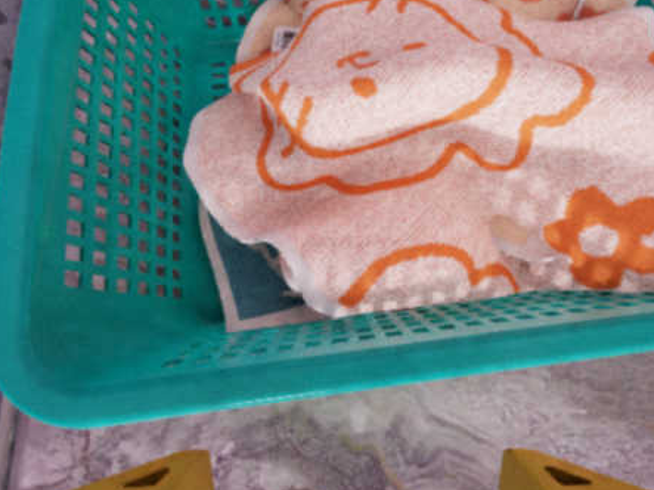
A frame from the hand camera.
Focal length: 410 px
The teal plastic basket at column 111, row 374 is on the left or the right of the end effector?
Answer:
Left.
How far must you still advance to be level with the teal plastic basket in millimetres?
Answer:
About 59 mm.
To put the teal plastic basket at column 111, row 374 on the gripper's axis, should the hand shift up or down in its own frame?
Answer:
Down.
